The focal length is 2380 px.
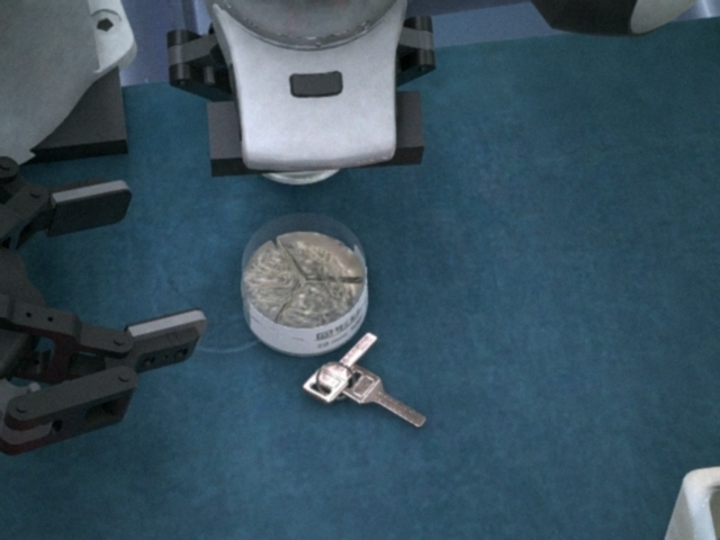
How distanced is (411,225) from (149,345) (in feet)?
0.67

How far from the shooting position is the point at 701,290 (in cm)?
113.8

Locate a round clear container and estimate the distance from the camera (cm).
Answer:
(299, 327), 109.6 cm

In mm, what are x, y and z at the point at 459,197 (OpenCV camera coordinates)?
(49, -36, 1166)

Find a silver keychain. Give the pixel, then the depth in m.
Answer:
[363, 387], 1.105 m

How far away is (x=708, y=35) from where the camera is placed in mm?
1219

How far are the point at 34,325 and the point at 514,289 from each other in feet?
0.87

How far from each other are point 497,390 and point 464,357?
0.078 ft

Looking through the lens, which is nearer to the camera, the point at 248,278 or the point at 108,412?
the point at 108,412

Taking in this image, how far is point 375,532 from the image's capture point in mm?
1071

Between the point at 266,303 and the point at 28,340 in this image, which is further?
the point at 266,303

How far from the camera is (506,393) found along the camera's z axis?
1109 mm

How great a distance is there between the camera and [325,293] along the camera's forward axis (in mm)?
1111

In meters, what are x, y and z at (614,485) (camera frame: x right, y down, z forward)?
(0.116, 0.098, 1.083)

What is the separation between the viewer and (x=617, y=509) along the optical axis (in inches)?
42.41

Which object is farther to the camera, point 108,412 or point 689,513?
point 108,412

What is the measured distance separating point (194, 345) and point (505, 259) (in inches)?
7.81

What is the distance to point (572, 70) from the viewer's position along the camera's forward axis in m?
1.21

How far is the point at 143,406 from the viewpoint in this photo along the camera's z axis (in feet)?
3.62
